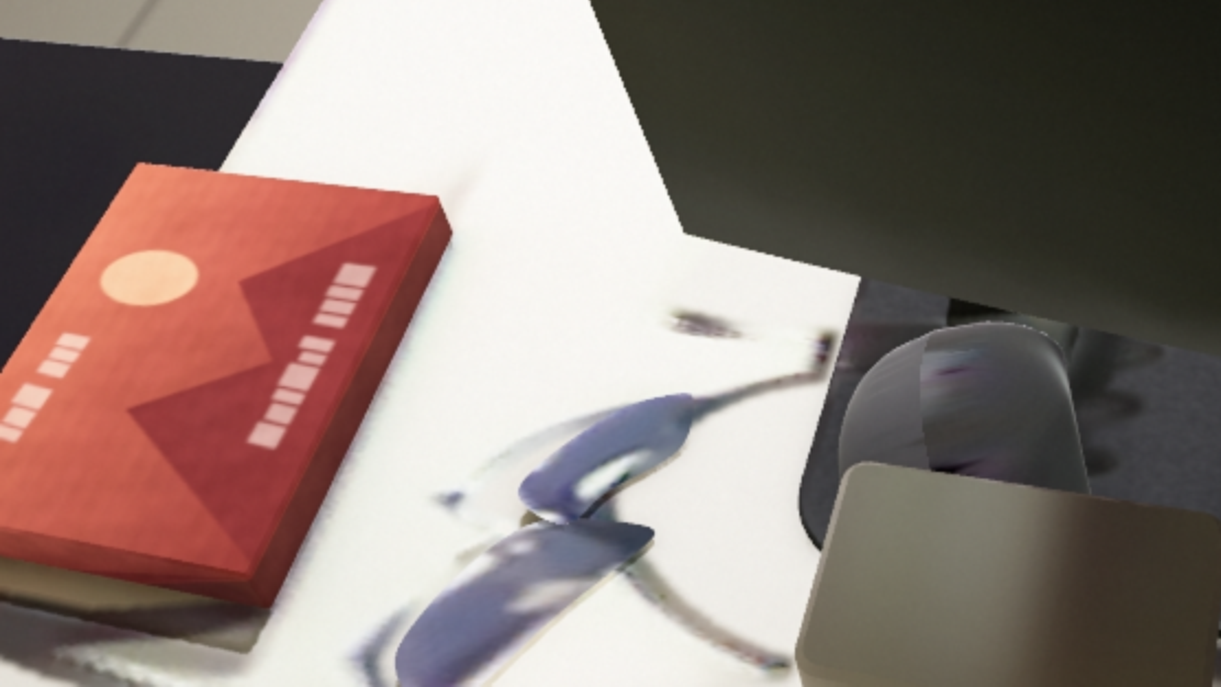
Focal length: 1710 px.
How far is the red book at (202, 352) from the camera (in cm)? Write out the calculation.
True size ≈ 15.4 cm
Edges: (95, 574), (287, 180)
Size in pixels = √((287 − 95)² + (574 − 180)²) = 438 px
Depth = focal length × true size / size in pixels = 1710 × 15.4 / 438 = 60.1 cm
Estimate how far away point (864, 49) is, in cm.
30.8
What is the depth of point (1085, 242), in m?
0.327
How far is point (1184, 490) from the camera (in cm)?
49.1
